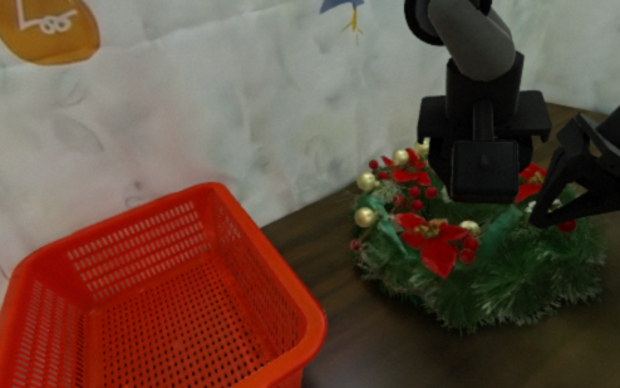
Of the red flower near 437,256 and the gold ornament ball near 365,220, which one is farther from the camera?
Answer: The gold ornament ball
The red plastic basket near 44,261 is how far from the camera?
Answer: Roughly 43.7 cm
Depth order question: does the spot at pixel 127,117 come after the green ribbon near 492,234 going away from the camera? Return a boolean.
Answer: True
